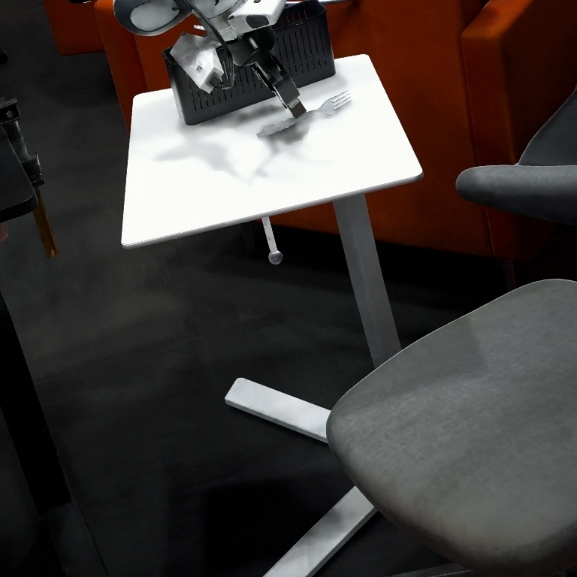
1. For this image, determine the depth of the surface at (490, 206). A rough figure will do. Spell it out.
two hundred seventy-three centimetres
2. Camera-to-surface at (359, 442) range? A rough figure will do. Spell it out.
two hundred thirty-seven centimetres
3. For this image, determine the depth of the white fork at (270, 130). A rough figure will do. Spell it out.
two hundred fifty-seven centimetres
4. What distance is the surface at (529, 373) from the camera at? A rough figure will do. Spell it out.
two hundred forty centimetres
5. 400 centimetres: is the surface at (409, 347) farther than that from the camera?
no
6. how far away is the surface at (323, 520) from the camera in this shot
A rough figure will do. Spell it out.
two hundred eighty-three centimetres
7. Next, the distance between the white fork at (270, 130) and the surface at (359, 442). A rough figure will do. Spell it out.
fifty-one centimetres
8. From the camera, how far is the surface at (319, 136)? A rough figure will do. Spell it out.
two hundred fifty-four centimetres
